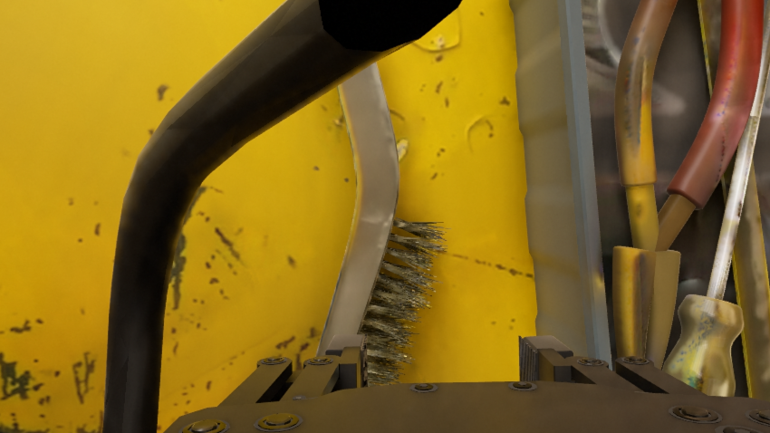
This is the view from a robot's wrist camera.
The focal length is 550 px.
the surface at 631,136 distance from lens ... 226 mm
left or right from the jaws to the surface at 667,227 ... right
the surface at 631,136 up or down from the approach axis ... up
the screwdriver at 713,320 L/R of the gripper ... right
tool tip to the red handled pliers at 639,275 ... 117 mm
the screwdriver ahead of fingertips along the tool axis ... 74 mm
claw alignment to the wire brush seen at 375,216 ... left 21 mm, up 38 mm
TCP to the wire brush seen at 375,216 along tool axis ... 91 mm
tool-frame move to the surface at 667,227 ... right 101 mm, up 34 mm, forward 81 mm
